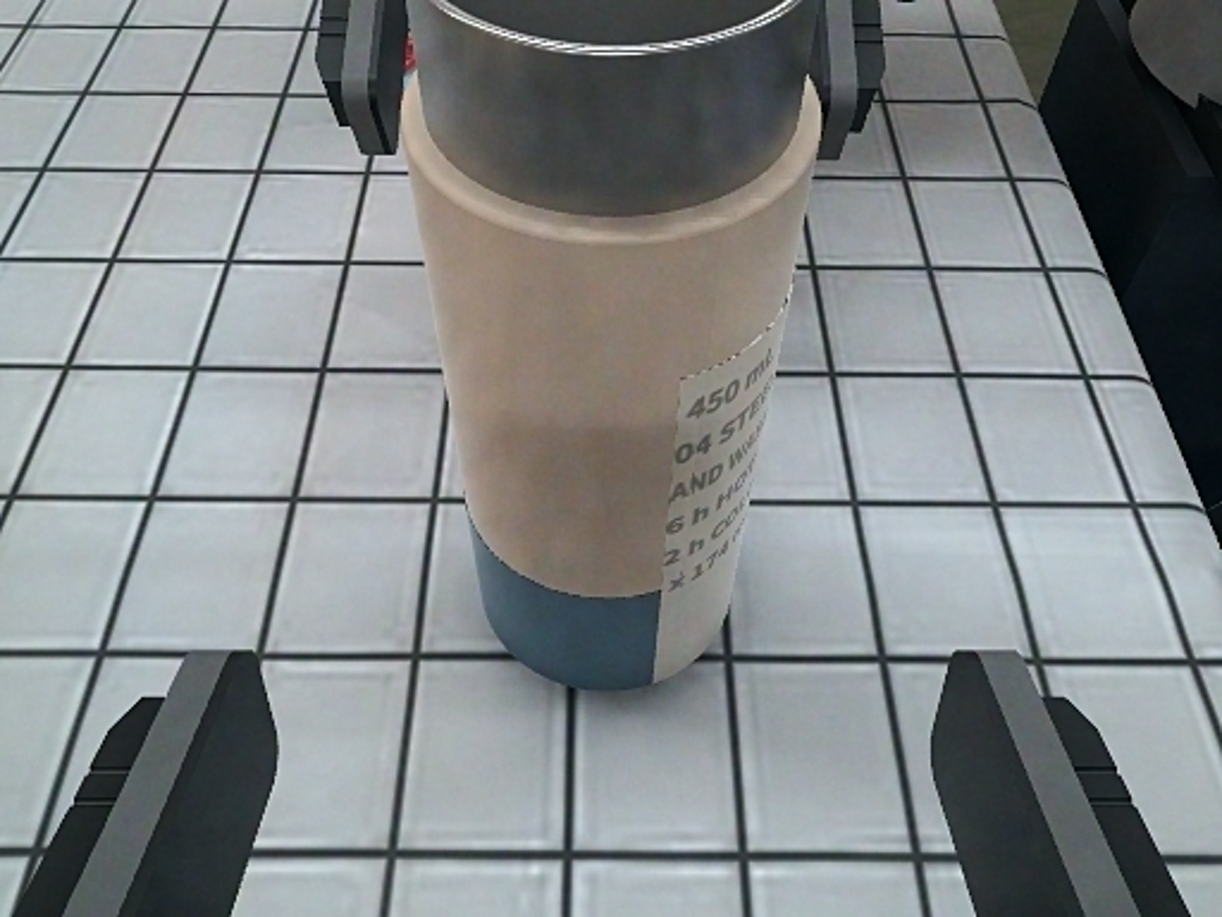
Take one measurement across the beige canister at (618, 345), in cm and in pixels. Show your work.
Actual size ≈ 5.8 cm
Opposite edges: (439, 345), (780, 345)
Size in the image = 780 − 439 = 341 px
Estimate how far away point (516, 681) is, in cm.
25.3
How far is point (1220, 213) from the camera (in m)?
0.394
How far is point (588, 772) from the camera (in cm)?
23.9
